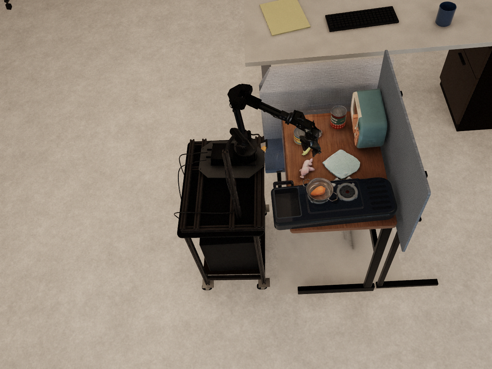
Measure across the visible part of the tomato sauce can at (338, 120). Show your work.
Actual span: about 10.2 cm
Edge pixels: (338, 129), (339, 105)
Span in pixels = sqrt((339 - 338)^2 + (129 - 105)^2) = 24 px
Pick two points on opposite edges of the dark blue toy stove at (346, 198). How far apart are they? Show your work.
Actual span: about 46.5 cm
Edge pixels: (272, 206), (394, 194)
Span in pixels = sqrt((394 - 272)^2 + (206 - 194)^2) = 123 px
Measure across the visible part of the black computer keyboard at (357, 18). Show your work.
Actual span: about 35.9 cm
Edge pixels: (327, 23), (396, 14)
Span in pixels = sqrt((396 - 327)^2 + (23 - 14)^2) = 70 px
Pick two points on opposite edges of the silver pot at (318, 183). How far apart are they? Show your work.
Actual span: about 10.1 cm
Edge pixels: (306, 191), (333, 188)
Span in pixels = sqrt((333 - 306)^2 + (191 - 188)^2) = 27 px
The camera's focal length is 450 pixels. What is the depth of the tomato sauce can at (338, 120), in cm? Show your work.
Depth = focal length * actual span / span in pixels = 450 * 10.2 / 24 = 191.2 cm
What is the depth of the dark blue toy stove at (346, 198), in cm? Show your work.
Depth = focal length * actual span / span in pixels = 450 * 46.5 / 123 = 170.1 cm
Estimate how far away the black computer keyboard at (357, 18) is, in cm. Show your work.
Depth = focal length * actual span / span in pixels = 450 * 35.9 / 70 = 230.8 cm
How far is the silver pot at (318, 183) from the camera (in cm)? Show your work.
Depth = focal length * actual span / span in pixels = 450 * 10.1 / 27 = 168.3 cm
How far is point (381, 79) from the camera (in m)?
1.86
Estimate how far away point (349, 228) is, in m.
1.71
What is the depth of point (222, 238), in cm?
202.8
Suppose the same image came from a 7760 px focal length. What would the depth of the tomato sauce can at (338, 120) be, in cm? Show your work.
Depth = focal length * actual span / span in pixels = 7760 * 10.2 / 24 = 3298.0 cm
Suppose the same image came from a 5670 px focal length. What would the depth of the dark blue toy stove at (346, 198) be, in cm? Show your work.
Depth = focal length * actual span / span in pixels = 5670 * 46.5 / 123 = 2143.5 cm
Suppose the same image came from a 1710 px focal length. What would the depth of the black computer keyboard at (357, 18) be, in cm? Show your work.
Depth = focal length * actual span / span in pixels = 1710 * 35.9 / 70 = 877.0 cm
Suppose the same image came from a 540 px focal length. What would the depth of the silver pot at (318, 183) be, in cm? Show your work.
Depth = focal length * actual span / span in pixels = 540 * 10.1 / 27 = 202.0 cm
